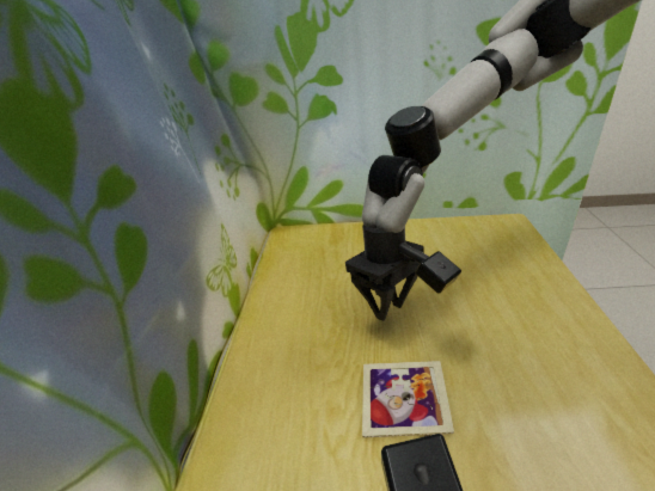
The depth of the wooden rocket puzzle board at <446, 412> is 0.427 metres.
Along the camera's viewing axis, the point at <403, 429> is 0.418 metres out.
The distance from the camera to the point at <620, 271> exceeds that to the point at <585, 358> by 1.264 metres.
Seen from the camera, the point at <416, 194> lies at a depth of 0.463 metres.
As the crow flies, the point at <416, 194> to the wooden rocket puzzle board at <446, 412> is 0.274 metres.
Of the point at <268, 262> and the point at <336, 372>, the camera is closer to the point at <336, 372>.
A straight line from the point at <330, 391> to the point at <403, 429> would be 0.113 metres long.
